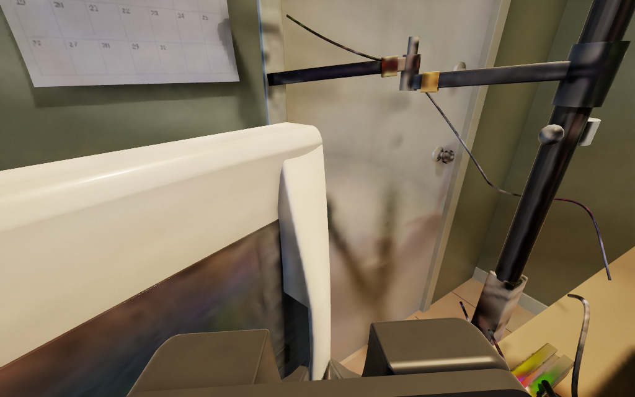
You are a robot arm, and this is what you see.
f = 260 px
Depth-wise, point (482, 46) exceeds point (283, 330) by 82 cm.
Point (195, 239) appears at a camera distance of 8 cm.
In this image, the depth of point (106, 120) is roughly 45 cm.
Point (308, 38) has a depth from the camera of 60 cm.
